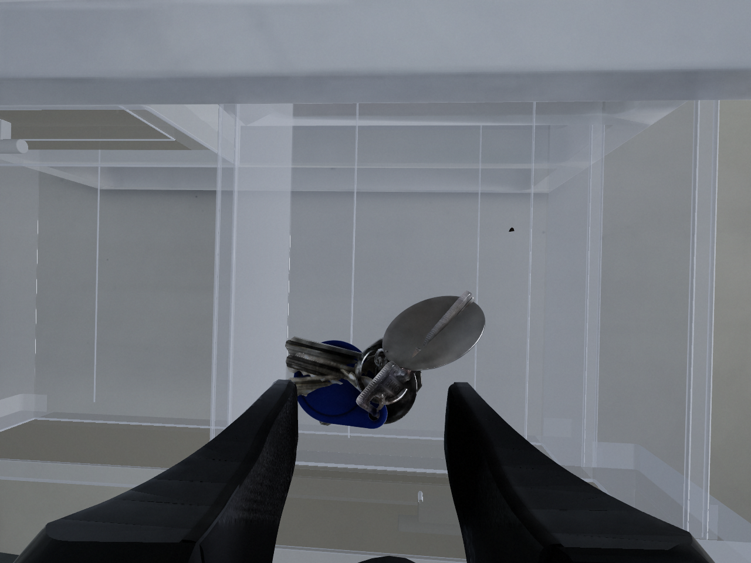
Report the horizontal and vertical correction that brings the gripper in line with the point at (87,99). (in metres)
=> left by 0.080, up by 0.081
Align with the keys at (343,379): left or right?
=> left
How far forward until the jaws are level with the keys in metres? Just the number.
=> 0.045
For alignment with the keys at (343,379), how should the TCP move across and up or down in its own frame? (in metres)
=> left by 0.012, down by 0.019
